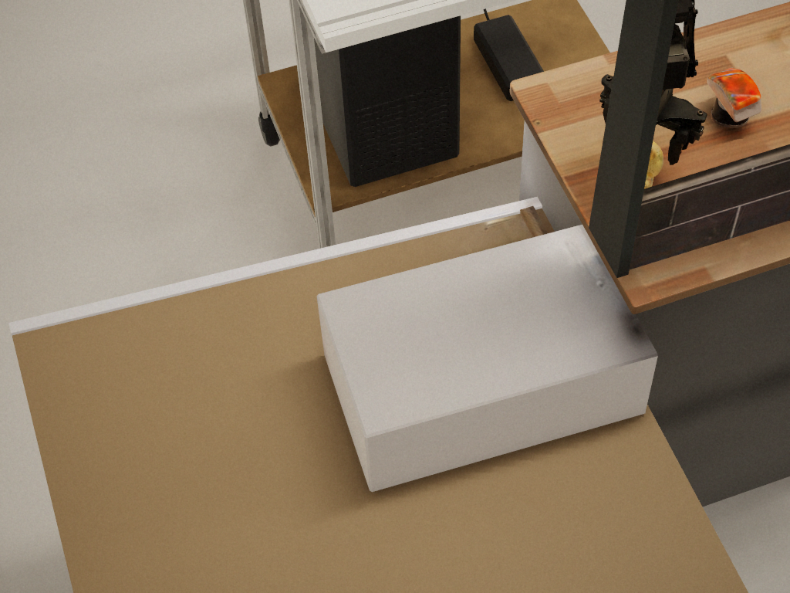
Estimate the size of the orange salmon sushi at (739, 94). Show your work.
Real size ≈ 5.5 cm
Endpoints: (722, 70), (753, 115)
Apparent size = √((753 - 722)² + (115 - 70)²) = 55 px
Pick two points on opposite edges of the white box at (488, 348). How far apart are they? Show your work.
Real size ≈ 18.8 cm
Endpoints: (462, 256), (518, 450)
Apparent size = √((518 - 462)² + (450 - 256)²) = 202 px
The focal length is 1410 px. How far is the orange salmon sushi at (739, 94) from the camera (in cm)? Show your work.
Distance = focal length · real size / apparent size = 1410 · 5.5 / 55 = 141.0 cm
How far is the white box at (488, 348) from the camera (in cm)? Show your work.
Distance = focal length · real size / apparent size = 1410 · 18.8 / 202 = 131.2 cm
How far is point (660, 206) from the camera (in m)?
1.231
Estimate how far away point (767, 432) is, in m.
1.686
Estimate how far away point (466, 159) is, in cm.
196.7
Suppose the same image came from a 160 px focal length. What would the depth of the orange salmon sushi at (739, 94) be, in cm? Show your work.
Distance = focal length · real size / apparent size = 160 · 5.5 / 55 = 16.0 cm
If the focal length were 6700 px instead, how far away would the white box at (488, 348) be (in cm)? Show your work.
Distance = focal length · real size / apparent size = 6700 · 18.8 / 202 = 623.6 cm
